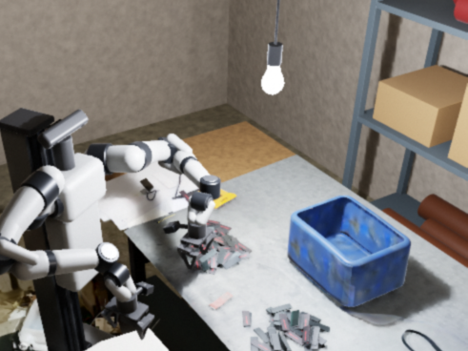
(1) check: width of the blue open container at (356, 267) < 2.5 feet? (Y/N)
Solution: Y
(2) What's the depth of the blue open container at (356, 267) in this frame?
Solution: About 5.9 feet
